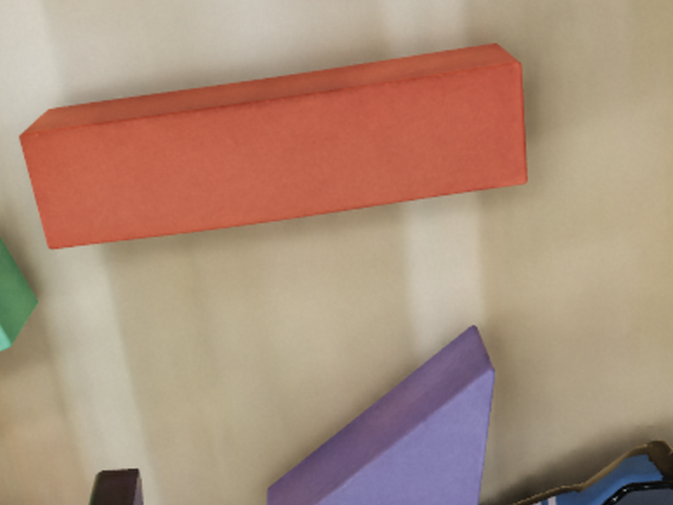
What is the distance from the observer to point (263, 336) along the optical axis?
1.191 ft

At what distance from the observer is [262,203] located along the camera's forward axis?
0.306 m

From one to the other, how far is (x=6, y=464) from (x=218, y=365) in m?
0.094

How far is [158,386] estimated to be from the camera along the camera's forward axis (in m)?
0.368

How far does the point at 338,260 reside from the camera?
0.354 metres

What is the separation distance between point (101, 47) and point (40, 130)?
1.69 inches

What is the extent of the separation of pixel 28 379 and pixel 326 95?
16.0cm

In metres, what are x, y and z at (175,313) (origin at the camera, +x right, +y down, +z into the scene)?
(-0.058, 0.022, 0.359)

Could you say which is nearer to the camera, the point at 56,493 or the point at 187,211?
the point at 187,211

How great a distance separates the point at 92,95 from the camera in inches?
13.08

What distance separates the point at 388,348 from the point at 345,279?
0.032 meters

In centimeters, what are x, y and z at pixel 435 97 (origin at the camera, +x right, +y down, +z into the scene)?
(2.9, -4.5, 29.7)

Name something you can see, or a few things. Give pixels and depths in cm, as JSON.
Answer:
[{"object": "purple triangle block", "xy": [381, 492], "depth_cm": 34.2}, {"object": "long red block", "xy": [410, 151], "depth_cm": 30.2}]

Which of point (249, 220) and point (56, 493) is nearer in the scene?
point (249, 220)

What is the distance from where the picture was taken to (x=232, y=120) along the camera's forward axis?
0.298 metres

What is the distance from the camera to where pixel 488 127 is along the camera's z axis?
301 millimetres

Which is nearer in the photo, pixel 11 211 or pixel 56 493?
pixel 11 211

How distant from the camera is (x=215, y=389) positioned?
369mm
